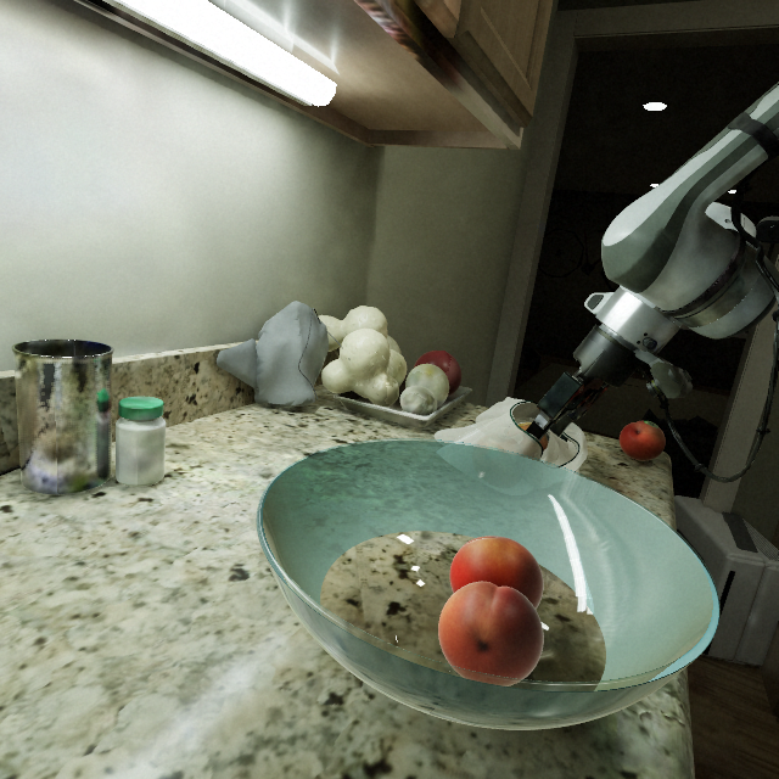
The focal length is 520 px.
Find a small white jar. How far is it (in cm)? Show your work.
Pixel: (146, 463)
Edge pixels: (140, 420), (140, 486)
Size in the image = 486 - 420 = 66 px
Real size ≈ 7.1 cm
Distance = focal length · real size / size in the image = 520 · 7.1 / 66 = 55.9 cm
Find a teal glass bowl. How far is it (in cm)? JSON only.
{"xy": [357, 514], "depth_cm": 45.1}
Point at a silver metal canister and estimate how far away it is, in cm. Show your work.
Pixel: (82, 450)
Edge pixels: (62, 339), (62, 493)
Size in the image = 493 - 339 = 154 px
Real size ≈ 15.9 cm
Distance = focal length · real size / size in the image = 520 · 15.9 / 154 = 53.7 cm
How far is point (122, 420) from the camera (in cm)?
53.5
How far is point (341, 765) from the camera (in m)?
0.281
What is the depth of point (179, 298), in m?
0.717
